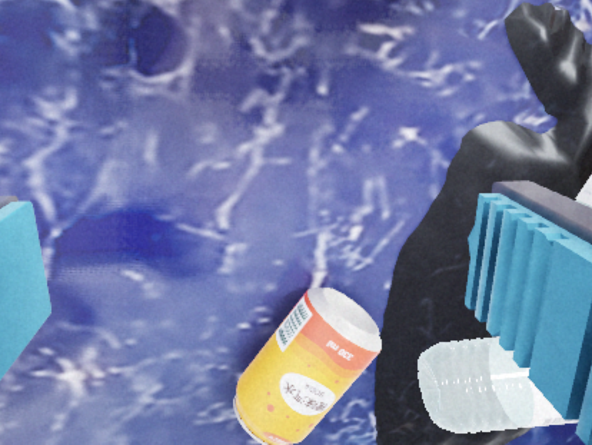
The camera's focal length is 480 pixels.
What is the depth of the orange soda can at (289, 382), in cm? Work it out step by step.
Physical size ≈ 12.5 cm
Edges: (247, 432), (358, 304)
Size in pixels = √((358 - 247)² + (432 - 304)²) = 169 px
Depth = focal length × physical size / size in pixels = 480 × 12.5 / 169 = 35.5 cm
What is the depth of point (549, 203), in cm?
6.7
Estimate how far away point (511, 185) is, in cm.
7.6
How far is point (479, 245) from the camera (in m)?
0.078
